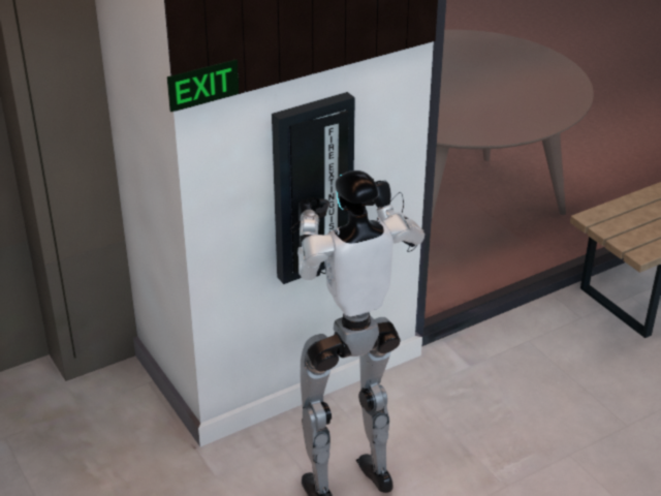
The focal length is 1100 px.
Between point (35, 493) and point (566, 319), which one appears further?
point (566, 319)

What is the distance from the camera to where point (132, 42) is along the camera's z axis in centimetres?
355.4

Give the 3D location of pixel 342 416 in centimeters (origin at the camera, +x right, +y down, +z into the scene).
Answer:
(4.7, 66.9, 436.4)

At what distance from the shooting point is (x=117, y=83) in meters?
3.818

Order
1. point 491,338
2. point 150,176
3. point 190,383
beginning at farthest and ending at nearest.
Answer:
point 491,338 → point 190,383 → point 150,176

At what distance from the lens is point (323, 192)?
3.847 m

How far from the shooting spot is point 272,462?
4164 mm

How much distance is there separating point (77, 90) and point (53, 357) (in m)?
1.264

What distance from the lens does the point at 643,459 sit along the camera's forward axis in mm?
4185

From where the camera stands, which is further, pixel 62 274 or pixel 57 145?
pixel 62 274

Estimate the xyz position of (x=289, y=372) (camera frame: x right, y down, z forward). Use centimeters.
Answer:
(-16.0, 48.7, 431.5)

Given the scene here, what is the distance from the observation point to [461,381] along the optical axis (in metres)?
4.535

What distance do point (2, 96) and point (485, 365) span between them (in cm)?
220.3

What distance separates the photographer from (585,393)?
448.2cm

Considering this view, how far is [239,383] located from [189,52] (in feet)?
4.623

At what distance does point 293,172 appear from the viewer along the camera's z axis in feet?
12.259

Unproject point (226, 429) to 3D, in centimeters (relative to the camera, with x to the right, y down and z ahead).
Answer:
(-40.1, 70.0, 425.5)

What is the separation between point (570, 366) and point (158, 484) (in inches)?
69.68

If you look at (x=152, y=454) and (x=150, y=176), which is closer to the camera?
(x=150, y=176)

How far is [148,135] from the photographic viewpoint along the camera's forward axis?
370.2 cm

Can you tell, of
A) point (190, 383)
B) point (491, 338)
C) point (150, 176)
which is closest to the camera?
point (150, 176)

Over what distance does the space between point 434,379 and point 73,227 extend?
5.170 ft

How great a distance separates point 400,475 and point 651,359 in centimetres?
128.1
